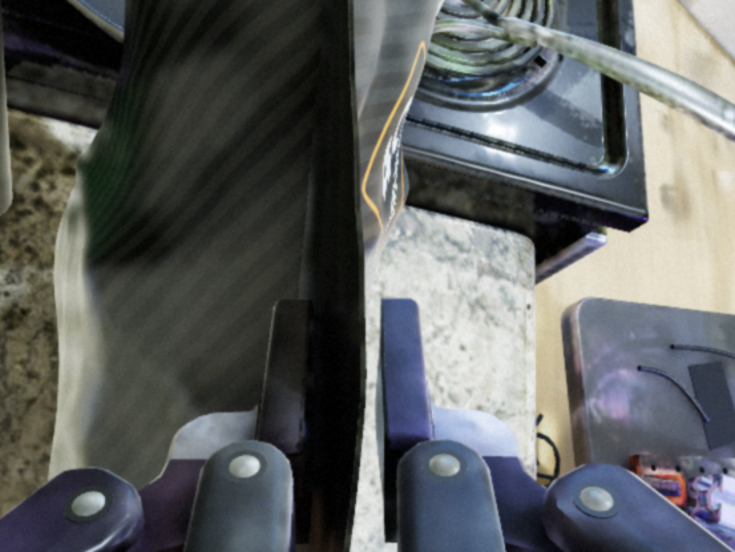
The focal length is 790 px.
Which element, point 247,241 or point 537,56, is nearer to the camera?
point 247,241

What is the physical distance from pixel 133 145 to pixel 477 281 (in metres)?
0.37

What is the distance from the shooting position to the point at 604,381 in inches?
27.70

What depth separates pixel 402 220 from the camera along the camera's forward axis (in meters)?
0.55

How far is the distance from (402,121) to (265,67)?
7.3cm

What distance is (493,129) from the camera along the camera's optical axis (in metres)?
0.54

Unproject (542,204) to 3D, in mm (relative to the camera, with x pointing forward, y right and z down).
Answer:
(542, 119, -49)

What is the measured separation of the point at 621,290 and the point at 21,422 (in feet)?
5.17

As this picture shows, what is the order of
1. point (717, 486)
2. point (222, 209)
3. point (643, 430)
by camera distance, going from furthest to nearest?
point (643, 430) > point (717, 486) > point (222, 209)

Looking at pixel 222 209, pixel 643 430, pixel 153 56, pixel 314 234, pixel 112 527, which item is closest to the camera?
pixel 112 527

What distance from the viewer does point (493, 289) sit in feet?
1.82

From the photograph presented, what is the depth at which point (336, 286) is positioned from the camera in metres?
0.13

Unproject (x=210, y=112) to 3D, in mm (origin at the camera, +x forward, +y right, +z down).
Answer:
(189, -38, -39)

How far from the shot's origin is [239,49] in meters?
0.19

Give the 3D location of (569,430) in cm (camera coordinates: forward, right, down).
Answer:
(162.8, 41.2, 31.4)

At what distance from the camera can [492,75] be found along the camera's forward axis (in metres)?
0.53

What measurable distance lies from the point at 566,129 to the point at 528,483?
0.49m

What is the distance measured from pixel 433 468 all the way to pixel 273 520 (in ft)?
0.07

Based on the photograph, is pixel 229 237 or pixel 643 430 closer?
pixel 229 237

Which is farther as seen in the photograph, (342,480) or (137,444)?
(137,444)

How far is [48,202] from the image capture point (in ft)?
1.51

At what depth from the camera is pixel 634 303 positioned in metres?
0.74
